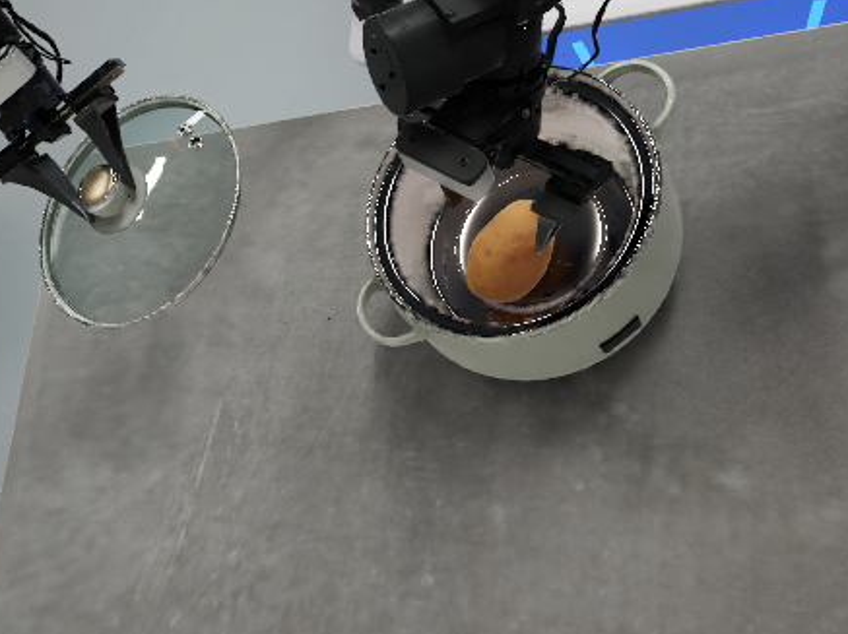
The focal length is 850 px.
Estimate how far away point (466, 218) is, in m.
0.79
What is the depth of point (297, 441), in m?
0.87
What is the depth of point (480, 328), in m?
0.67
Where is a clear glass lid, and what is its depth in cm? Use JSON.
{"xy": [175, 220], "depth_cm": 75.0}
